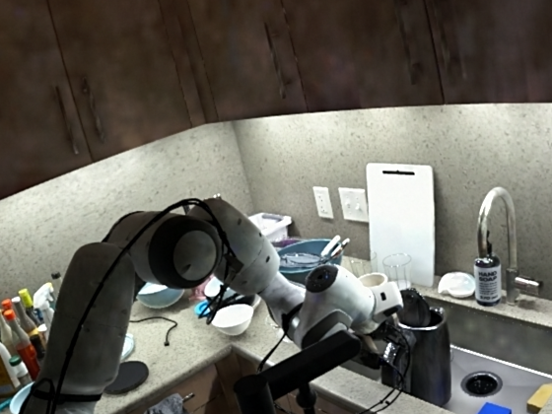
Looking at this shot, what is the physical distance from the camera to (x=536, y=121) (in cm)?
113.8

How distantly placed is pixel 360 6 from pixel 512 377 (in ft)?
3.336

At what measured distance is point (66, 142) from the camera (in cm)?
139.7

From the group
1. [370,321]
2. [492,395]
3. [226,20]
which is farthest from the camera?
[226,20]

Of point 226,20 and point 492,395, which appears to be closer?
point 492,395

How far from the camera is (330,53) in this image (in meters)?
1.183

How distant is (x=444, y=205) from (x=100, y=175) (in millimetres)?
1177

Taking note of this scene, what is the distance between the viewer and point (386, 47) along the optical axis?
3.467ft

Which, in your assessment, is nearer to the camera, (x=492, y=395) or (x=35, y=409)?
(x=35, y=409)

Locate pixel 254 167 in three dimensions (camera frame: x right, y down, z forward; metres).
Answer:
(-0.087, -0.165, 2.103)

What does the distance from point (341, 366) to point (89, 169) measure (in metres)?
1.110

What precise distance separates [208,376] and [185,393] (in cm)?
8.9

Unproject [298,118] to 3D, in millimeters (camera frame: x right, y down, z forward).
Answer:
(80, -314, 1800)

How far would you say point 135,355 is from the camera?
148.8cm

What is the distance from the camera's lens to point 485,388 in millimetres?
1256

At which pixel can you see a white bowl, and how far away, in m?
(237, 320), 1.530 m

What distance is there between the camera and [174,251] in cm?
65.5

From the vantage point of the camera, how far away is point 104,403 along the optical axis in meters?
1.259
